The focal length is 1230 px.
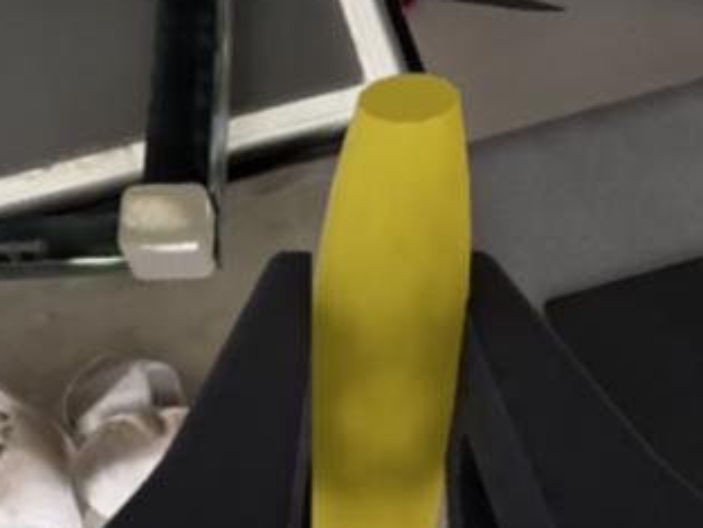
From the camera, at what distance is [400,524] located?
4.24 inches

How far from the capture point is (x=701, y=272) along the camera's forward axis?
28.49 inches

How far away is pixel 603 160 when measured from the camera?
2.529ft

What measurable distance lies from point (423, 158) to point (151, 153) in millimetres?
237

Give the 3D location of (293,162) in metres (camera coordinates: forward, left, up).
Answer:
(0.317, 0.015, 0.026)

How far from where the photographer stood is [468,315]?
90 mm

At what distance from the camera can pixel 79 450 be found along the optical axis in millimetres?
309

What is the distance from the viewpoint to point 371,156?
7.8cm

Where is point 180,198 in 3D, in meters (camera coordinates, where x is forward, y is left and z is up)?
(0.282, 0.039, 0.015)

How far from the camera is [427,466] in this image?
0.103 meters

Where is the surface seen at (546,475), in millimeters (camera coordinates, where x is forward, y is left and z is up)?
(68, -11, -12)

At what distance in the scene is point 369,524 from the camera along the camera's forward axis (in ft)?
0.350

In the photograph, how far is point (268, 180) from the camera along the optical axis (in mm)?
319
